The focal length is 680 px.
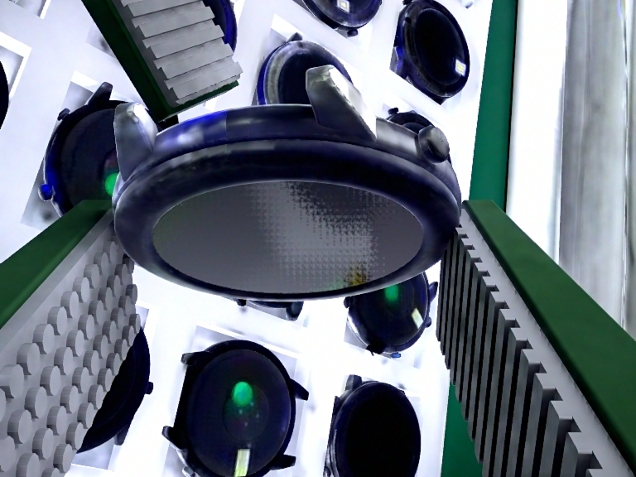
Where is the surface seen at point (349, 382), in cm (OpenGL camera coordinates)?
(1.3, -5.9, -28.0)

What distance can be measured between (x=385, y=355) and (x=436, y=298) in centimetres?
3.8

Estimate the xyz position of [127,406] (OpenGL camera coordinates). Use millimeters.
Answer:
(-59, -52, -212)

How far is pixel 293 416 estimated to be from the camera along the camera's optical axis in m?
0.257

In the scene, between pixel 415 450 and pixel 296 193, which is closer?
pixel 296 193

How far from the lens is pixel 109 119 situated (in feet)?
0.732

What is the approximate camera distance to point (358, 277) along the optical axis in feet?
0.370

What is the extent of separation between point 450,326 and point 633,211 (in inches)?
15.63

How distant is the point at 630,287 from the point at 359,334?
9.16 inches

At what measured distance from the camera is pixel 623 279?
17.25 inches

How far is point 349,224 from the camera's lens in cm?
9.5

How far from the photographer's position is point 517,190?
452 mm

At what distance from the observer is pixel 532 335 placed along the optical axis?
0.067m

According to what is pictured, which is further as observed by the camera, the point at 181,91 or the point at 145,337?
the point at 145,337

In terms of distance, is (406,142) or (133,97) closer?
(406,142)

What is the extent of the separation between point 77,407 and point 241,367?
0.523 ft

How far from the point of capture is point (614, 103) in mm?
480
